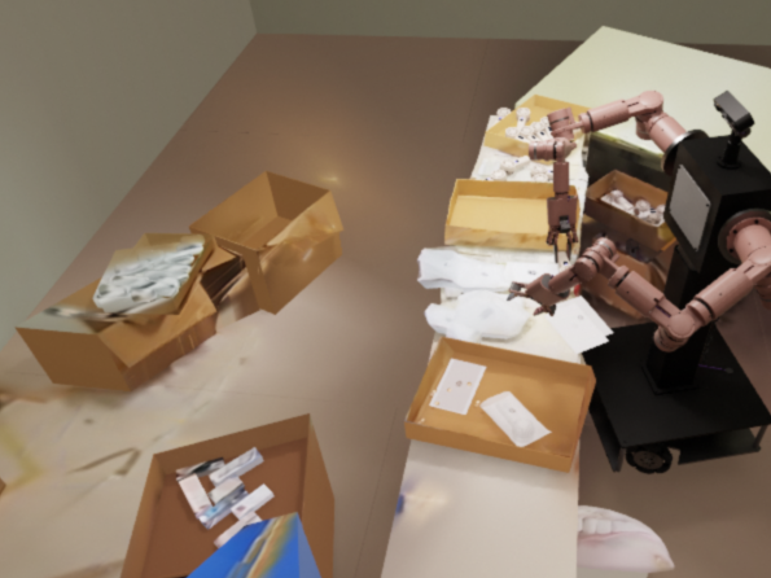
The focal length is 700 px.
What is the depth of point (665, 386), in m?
2.57
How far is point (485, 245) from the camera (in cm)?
242.8
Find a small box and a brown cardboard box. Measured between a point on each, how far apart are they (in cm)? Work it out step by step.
Small box: pixel (206, 519), depth ≈ 214.5 cm
Brown cardboard box: pixel (535, 389), depth ≈ 196.0 cm
Offset in the image plane ≈ 107.2 cm
Depth offset = 214.5 - 196.0 = 18.5 cm
Total distance = sqrt(offset in the image plane^2 + depth offset^2) = sqrt(107.2^2 + 18.5^2) = 108.8 cm
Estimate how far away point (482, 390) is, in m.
1.96
